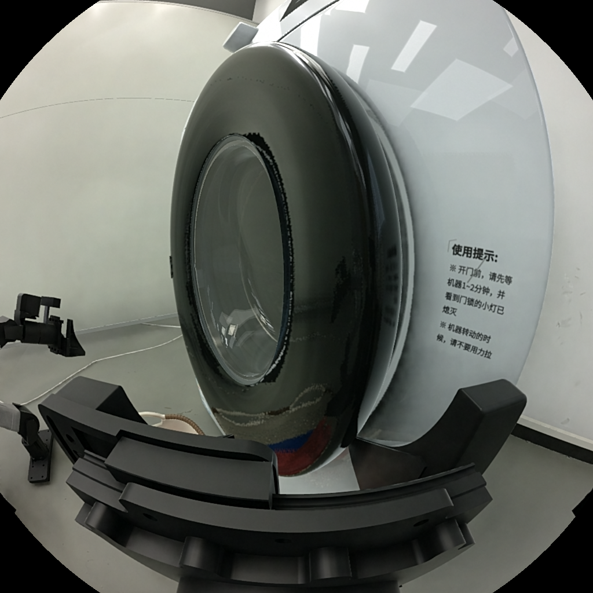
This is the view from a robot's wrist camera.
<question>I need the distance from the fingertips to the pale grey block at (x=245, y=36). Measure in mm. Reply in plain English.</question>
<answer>445 mm in a straight line.</answer>
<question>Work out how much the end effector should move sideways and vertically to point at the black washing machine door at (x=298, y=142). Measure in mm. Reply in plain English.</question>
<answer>It needs 4 mm right and 172 mm up.</answer>
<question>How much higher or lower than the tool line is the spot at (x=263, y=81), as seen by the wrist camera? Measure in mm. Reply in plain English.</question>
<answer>234 mm up in the wrist view.</answer>
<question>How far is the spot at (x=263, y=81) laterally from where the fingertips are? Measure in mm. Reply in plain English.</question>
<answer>That's 19 mm left.</answer>
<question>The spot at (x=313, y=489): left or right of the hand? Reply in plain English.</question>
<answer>It's right for the spot at (x=313, y=489).</answer>
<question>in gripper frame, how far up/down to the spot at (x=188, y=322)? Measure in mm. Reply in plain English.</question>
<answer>Go 32 mm down.</answer>
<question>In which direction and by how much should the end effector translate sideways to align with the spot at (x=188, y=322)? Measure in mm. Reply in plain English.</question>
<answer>Estimate: 192 mm left.</answer>
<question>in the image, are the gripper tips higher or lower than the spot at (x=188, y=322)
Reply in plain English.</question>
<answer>The gripper tips are lower in the image.</answer>
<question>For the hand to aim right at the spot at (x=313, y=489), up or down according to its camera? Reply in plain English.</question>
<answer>The answer is down.</answer>
